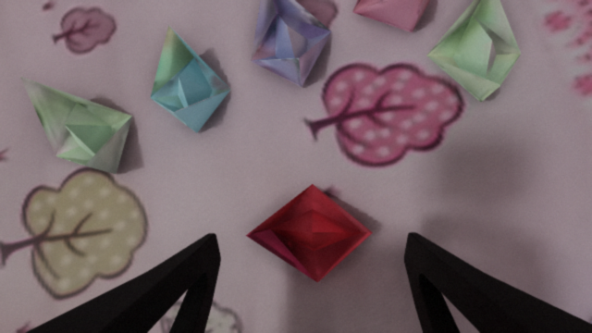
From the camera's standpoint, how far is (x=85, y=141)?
16.3cm

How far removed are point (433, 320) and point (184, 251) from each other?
82mm

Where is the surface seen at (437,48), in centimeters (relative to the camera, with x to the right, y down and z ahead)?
(8.2, -6.8, 16.3)

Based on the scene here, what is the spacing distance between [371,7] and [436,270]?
145 millimetres

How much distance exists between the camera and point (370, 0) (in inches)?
6.74

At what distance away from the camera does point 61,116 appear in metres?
0.176

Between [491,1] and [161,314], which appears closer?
[161,314]

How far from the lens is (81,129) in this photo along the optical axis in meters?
0.162

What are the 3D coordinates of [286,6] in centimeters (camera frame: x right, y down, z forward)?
(-0.6, -9.6, 16.9)

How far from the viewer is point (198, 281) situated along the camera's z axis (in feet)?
0.326

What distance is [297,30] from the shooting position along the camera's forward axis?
176 millimetres

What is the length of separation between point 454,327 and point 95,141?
7.81 inches

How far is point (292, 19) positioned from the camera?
17.7 cm

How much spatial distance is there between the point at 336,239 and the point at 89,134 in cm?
15.6

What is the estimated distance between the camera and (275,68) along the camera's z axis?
0.552 ft

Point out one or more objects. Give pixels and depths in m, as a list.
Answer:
- light blue paper boat [176,90]: 0.181 m
- green paper boat [480,31]: 0.151 m
- red paper boat [309,239]: 0.147 m
- lavender paper boat [277,41]: 0.171 m

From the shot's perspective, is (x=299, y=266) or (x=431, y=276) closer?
(x=431, y=276)

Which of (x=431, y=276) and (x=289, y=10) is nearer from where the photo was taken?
(x=431, y=276)
